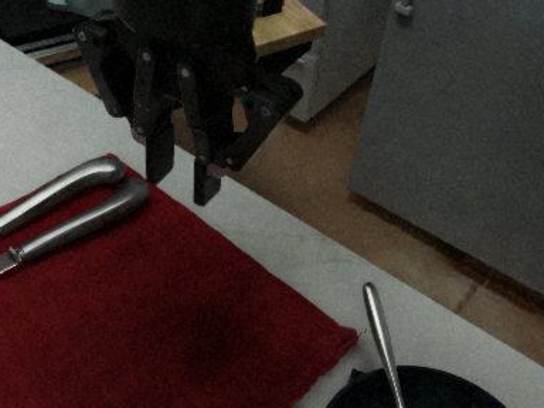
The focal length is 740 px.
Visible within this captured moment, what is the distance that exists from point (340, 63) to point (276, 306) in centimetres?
162.2

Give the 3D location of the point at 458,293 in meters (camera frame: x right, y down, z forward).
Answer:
(0.437, 0.211, 1.752)

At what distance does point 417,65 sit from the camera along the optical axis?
1.571 meters

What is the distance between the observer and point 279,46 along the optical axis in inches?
44.96

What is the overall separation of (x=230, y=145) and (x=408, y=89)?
1.264 metres

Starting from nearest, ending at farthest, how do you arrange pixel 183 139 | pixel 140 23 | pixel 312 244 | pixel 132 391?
pixel 140 23 < pixel 132 391 < pixel 312 244 < pixel 183 139

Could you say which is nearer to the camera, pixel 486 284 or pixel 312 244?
pixel 312 244

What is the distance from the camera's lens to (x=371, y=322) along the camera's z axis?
1.499 ft

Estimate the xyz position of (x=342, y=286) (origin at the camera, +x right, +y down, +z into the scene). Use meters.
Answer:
(0.050, 0.059, 0.531)

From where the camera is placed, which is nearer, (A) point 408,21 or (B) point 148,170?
(B) point 148,170

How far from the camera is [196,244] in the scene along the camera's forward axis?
1.767 feet

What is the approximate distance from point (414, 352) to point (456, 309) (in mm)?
1272

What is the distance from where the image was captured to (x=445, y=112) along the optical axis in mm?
1591

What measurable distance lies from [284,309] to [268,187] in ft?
4.699

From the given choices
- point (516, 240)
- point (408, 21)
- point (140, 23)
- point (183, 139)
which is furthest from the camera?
point (183, 139)

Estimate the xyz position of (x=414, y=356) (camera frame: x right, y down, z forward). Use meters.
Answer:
(0.095, 0.102, 0.496)

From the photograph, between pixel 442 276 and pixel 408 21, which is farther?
pixel 442 276

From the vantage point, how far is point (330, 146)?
6.836 ft

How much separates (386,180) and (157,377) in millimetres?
1392

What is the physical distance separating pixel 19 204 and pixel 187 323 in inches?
6.20

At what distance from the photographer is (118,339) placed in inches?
18.62

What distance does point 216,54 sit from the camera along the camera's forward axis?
0.372 meters

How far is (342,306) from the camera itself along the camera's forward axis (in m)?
0.518
